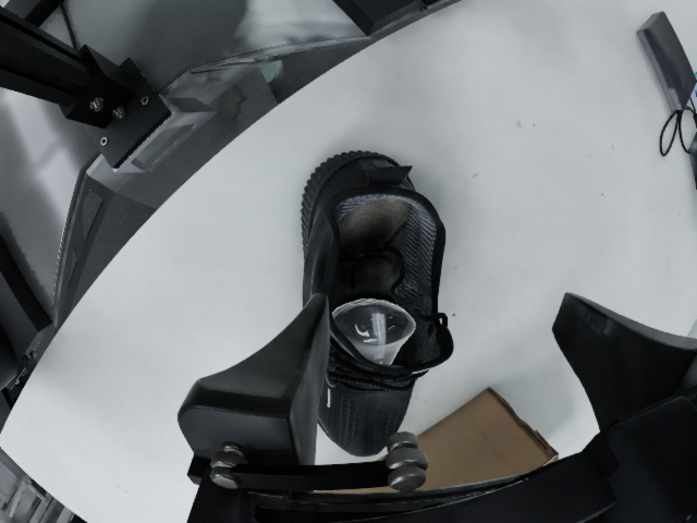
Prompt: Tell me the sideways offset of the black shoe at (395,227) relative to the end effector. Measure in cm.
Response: 1.0 cm left.

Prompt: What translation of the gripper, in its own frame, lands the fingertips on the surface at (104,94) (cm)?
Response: 22.4 cm left, 11.2 cm up and 9.8 cm forward.

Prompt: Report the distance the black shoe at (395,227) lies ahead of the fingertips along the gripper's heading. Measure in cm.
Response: 11.3 cm.

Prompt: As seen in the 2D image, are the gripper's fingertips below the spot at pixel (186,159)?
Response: Yes.

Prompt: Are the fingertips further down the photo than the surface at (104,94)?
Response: Yes.

